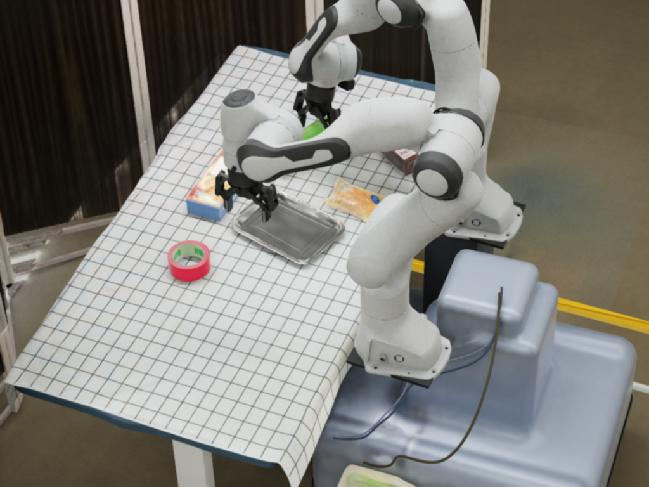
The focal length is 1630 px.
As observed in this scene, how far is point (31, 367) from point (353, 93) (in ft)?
4.134

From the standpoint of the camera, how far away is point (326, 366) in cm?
374.3

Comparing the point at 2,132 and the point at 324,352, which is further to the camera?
the point at 2,132

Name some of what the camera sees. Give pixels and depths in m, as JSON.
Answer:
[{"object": "red tape roll", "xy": [179, 253], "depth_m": 4.001}, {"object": "steel tray", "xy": [286, 226], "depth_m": 4.088}, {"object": "orange food packet", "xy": [343, 194], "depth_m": 4.139}]

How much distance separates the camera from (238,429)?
11.848ft

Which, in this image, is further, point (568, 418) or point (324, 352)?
point (568, 418)

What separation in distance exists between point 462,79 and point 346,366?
0.719 metres

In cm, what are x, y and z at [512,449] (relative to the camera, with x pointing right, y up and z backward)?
(46.3, -50.8, -400.9)

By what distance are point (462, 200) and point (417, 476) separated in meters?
0.931

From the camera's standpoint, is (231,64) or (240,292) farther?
(231,64)

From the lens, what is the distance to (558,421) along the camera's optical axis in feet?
13.362

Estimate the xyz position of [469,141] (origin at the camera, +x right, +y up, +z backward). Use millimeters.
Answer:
(292, 205, -3283)

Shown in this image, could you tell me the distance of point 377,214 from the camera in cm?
355.1

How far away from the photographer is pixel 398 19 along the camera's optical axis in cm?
369.0

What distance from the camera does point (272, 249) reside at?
4010mm

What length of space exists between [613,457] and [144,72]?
1.749 m

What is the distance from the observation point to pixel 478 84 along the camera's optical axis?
12.467 feet

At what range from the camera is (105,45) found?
465.4cm
